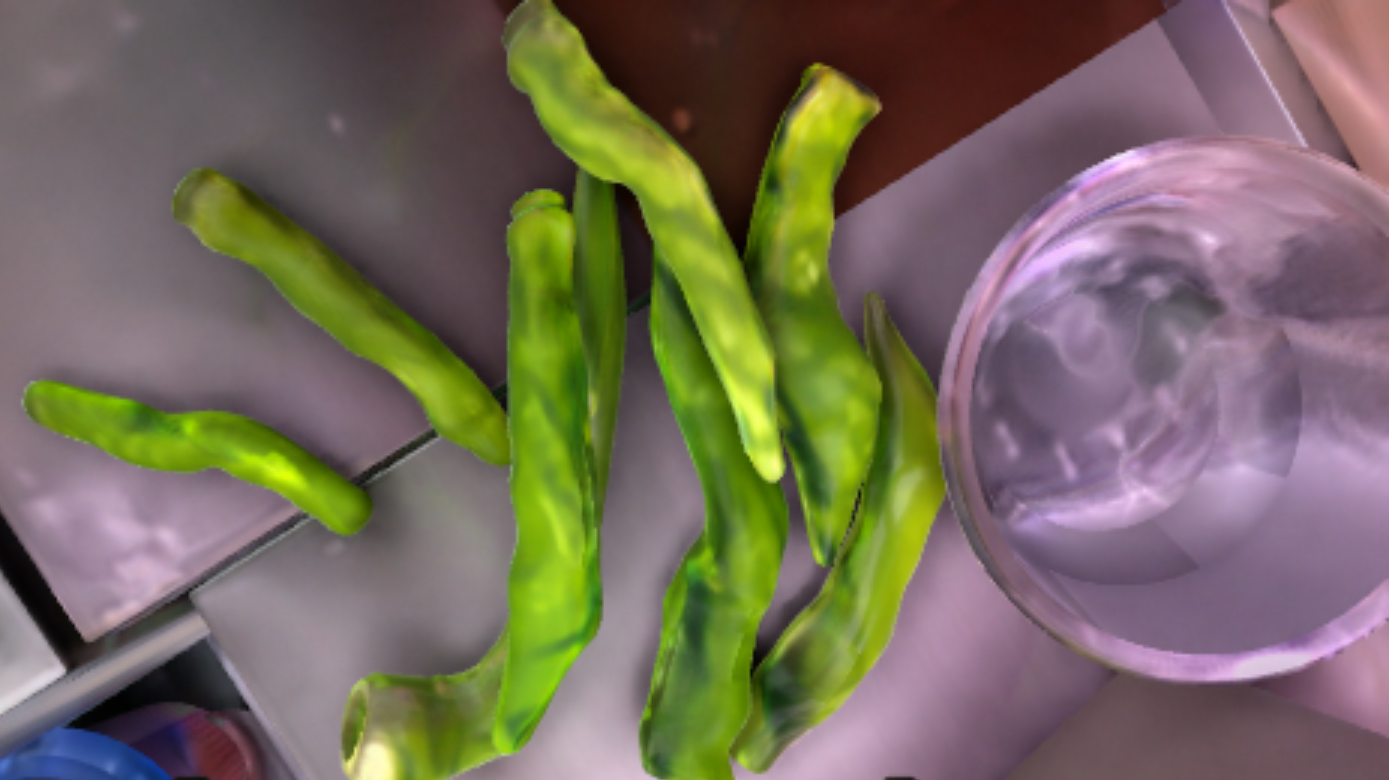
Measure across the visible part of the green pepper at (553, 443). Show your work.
Actual span ≈ 19.6 cm
Edges: (546, 707), (561, 195)
Span in the image = √((561 − 546)² + (707 − 195)²) = 512 px
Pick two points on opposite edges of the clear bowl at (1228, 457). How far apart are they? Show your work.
Actual span ≈ 18.6 cm
Edges: (1162, 141), (1162, 683)
Span in the image = 683 − 141 = 542 px
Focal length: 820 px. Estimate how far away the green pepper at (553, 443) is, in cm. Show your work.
Distance = focal length × actual span / span in the image = 820 × 19.6 / 512 = 31.4 cm
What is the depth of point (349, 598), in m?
0.36
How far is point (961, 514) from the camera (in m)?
0.28
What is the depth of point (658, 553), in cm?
35.7
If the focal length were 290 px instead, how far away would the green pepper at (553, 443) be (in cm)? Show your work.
Distance = focal length × actual span / span in the image = 290 × 19.6 / 512 = 11.1 cm
